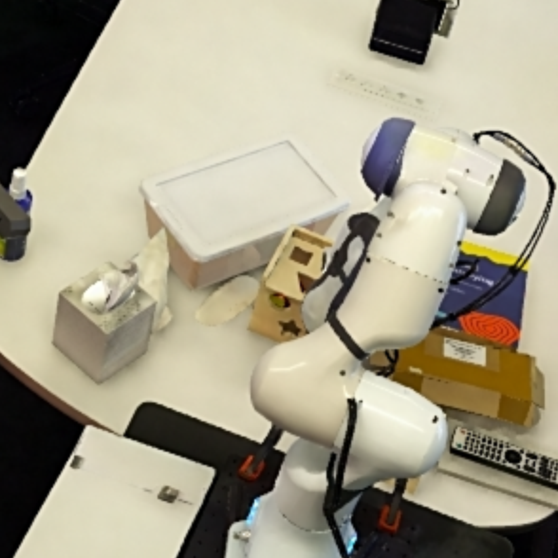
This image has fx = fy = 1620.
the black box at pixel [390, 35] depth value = 3.3 metres
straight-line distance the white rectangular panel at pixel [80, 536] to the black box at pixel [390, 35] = 1.4 metres
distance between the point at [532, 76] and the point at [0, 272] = 1.3 metres
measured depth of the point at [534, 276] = 3.0 metres
